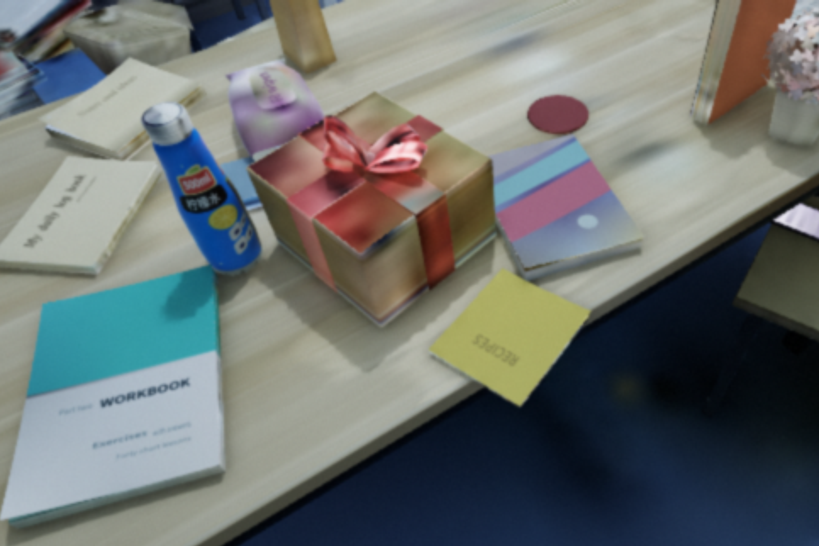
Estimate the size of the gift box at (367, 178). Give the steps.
True size ≈ 21.8 cm
Edge pixels: (322, 119), (444, 277)
Apparent size = √((444 − 322)² + (277 − 119)²) = 200 px
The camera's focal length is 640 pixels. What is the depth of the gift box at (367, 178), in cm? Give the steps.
Distance = focal length × true size ÷ apparent size = 640 × 21.8 ÷ 200 = 69.8 cm
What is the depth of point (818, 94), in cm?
79.5
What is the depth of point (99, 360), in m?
0.69
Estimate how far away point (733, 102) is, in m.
0.93
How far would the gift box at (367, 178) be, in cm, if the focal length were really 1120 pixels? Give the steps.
Distance = focal length × true size ÷ apparent size = 1120 × 21.8 ÷ 200 = 122.1 cm
